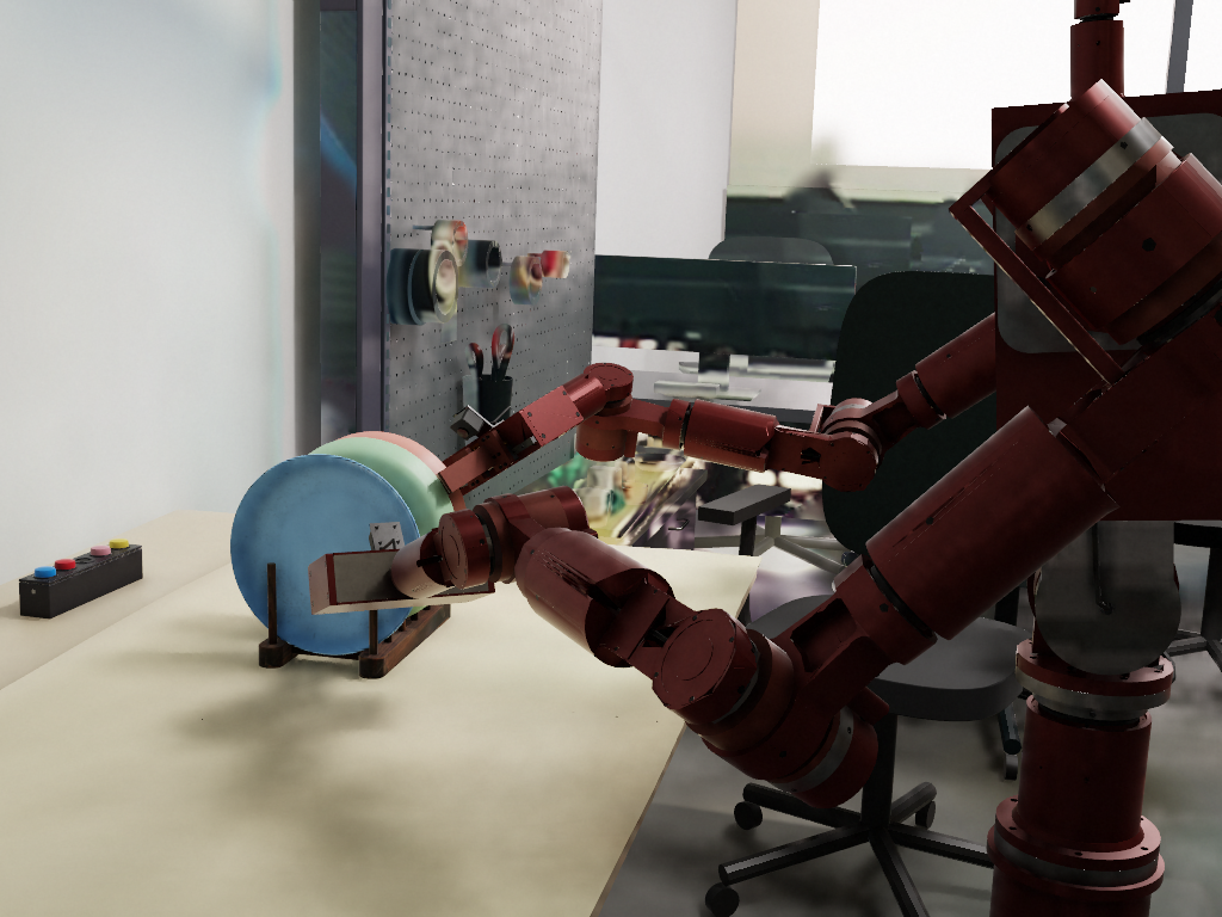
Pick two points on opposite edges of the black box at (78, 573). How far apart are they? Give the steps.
Real span: about 5.1 cm
Edges: (72, 559), (89, 601)
Span in pixels = sqrt((89 - 72)^2 + (601 - 559)^2) = 45 px
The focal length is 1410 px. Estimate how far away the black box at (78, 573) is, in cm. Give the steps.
Depth = focal length * real span / span in pixels = 1410 * 5.1 / 45 = 159.8 cm
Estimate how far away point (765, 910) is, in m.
2.505
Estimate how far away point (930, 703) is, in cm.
226.6
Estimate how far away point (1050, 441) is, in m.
0.759
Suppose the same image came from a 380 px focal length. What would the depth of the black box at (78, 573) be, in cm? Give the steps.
Depth = focal length * real span / span in pixels = 380 * 5.1 / 45 = 43.1 cm
